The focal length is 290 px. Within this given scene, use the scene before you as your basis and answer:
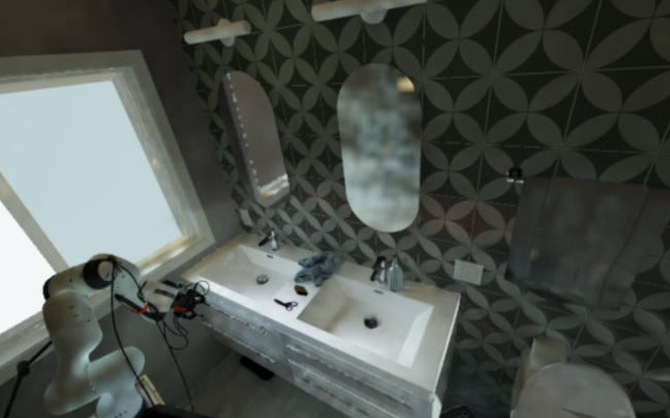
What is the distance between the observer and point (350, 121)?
121.3 centimetres

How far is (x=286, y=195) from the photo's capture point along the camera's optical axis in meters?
1.64

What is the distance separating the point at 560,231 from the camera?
921mm

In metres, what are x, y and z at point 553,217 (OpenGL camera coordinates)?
(0.712, -0.027, -0.911)

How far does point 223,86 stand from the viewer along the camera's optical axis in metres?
1.50

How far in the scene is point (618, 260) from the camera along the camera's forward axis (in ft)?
2.88

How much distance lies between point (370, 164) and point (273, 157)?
0.57 metres

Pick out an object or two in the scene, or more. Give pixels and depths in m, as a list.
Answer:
- grey blue cloth [320,263]: 1.540 m
- window [75,175]: 1.338 m
- bathroom furniture [335,367]: 1.289 m
- grey towel [608,219]: 0.834 m

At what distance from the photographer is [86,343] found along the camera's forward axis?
36.70 inches

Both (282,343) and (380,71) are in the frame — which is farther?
(282,343)

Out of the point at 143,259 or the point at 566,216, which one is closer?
the point at 566,216

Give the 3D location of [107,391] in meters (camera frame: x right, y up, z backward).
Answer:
(-0.725, -0.583, -0.951)

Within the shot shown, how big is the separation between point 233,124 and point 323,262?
0.90 m

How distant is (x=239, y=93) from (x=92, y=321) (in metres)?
1.11

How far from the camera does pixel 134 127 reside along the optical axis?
4.920 ft

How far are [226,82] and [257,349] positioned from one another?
4.832 ft

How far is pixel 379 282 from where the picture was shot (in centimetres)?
148.3

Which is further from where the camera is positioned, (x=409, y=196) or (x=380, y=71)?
(x=409, y=196)
